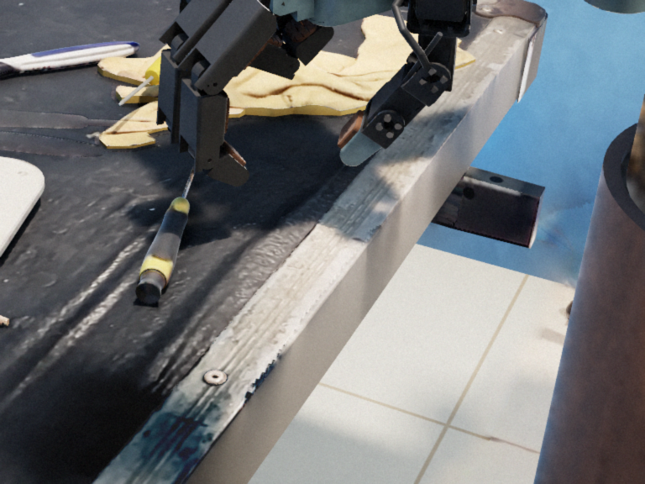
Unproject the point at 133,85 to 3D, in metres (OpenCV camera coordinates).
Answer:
(-0.128, -0.106, 0.837)

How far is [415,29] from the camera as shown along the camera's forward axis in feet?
2.016

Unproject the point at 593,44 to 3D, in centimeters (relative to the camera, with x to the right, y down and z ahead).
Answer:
(38.7, -28.2, 176.4)

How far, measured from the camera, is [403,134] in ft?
2.633

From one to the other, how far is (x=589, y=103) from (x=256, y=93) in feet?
3.588

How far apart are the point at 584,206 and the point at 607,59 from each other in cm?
24.2

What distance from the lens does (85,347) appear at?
23.36 inches

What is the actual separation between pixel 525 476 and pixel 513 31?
791 millimetres

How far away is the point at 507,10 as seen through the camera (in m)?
0.995

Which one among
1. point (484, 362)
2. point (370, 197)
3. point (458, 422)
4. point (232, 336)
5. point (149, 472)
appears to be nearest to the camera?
point (149, 472)

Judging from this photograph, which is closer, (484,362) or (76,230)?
(76,230)

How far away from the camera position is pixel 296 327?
617 millimetres

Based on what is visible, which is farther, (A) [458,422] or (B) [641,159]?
(A) [458,422]

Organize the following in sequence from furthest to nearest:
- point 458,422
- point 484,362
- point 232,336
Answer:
1. point 484,362
2. point 458,422
3. point 232,336

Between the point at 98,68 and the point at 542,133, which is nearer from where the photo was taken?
the point at 98,68

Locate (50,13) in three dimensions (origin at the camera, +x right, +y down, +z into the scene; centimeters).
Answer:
(-20.4, -17.1, 92.9)

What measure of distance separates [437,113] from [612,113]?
3.402 ft

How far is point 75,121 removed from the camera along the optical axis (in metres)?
0.787

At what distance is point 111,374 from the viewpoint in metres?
0.578

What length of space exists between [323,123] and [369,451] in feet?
2.872

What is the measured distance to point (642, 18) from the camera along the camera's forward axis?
171.9 cm

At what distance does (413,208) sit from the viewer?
76.6cm

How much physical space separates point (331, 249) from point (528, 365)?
3.805 ft
